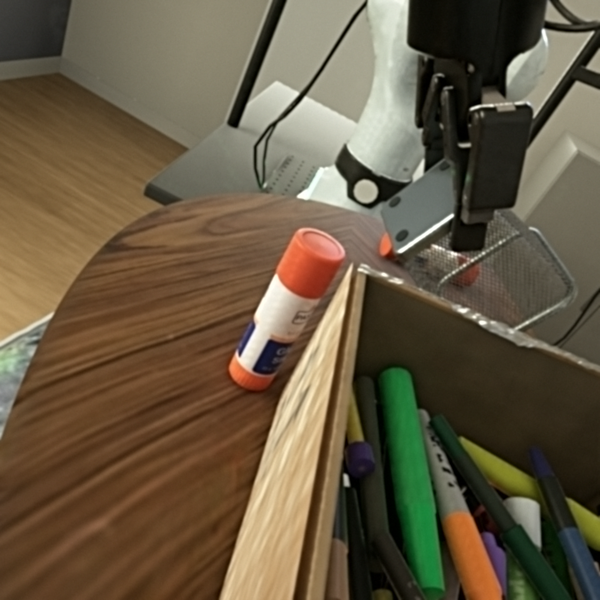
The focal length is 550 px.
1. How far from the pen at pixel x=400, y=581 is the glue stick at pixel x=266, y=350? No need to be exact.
About 14 centimetres apart.
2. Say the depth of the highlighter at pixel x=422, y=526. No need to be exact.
Estimated at 21 centimetres.
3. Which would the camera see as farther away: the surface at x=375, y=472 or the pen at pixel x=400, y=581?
The surface at x=375, y=472 is farther.
